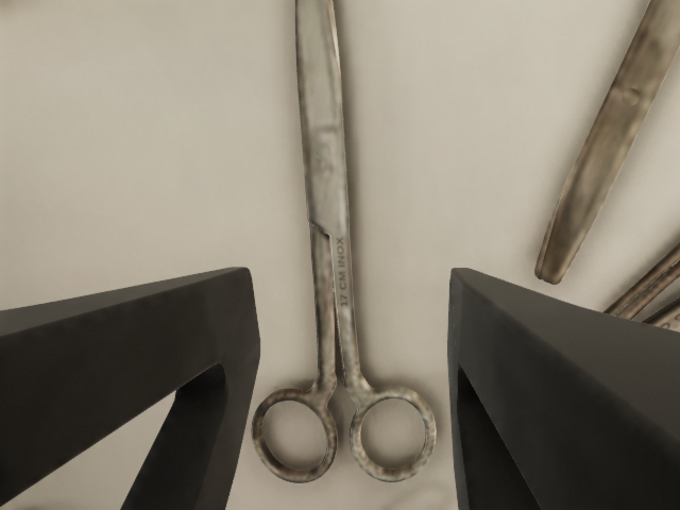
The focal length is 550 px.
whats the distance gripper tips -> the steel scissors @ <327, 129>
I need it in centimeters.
The distance separating the steel scissors @ <327, 129> from the fingertips is 8.2 cm.
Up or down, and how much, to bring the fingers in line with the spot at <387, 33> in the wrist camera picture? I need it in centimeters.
Seen from the wrist camera, the spot at <387, 33> sits off the gripper axis vertically, at 3.1 cm up.
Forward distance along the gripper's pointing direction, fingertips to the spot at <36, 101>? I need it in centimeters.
The spot at <36, 101> lies ahead of the gripper tips, along the gripper axis, by 9.3 cm.
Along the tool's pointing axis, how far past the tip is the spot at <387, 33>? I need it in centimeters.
Along the gripper's pointing direction, the spot at <387, 33> lies ahead of the fingertips by 9.3 cm.
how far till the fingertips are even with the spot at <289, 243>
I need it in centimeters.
Along the tool axis, the spot at <289, 243> sits beyond the tool tip by 7.8 cm.
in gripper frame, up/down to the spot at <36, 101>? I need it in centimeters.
In gripper coordinates, the vertical delta from the gripper's pointing axis to the spot at <36, 101> is 1.3 cm up.
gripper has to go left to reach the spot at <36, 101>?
yes
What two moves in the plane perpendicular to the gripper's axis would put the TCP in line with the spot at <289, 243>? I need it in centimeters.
The in-plane displacement from the gripper axis to the spot at <289, 243> amounts to 2.6 cm left and 2.5 cm down.
